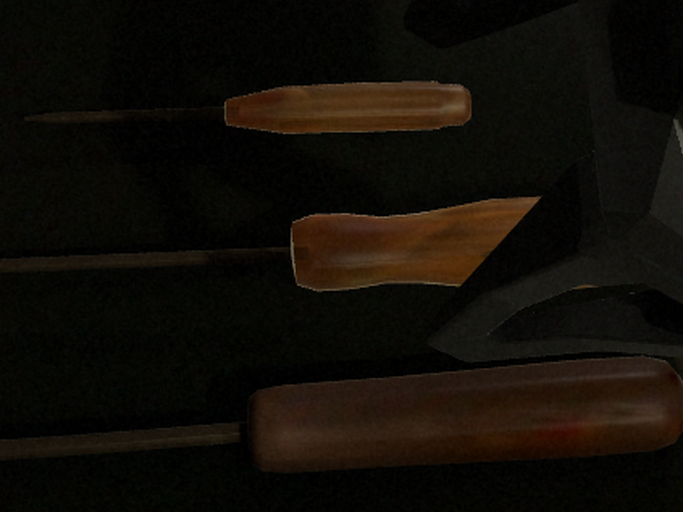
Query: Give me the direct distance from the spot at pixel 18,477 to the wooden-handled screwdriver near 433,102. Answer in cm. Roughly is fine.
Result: ~17 centimetres
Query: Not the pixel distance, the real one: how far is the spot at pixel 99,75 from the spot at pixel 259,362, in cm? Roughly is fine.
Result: ~12 centimetres
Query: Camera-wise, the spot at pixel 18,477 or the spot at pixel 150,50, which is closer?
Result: the spot at pixel 18,477
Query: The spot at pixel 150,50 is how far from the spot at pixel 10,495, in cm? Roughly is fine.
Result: ~16 centimetres
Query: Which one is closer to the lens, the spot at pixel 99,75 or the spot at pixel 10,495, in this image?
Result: the spot at pixel 10,495
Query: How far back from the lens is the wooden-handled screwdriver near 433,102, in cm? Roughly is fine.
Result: ~50 centimetres
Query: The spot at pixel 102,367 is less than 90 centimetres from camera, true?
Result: yes
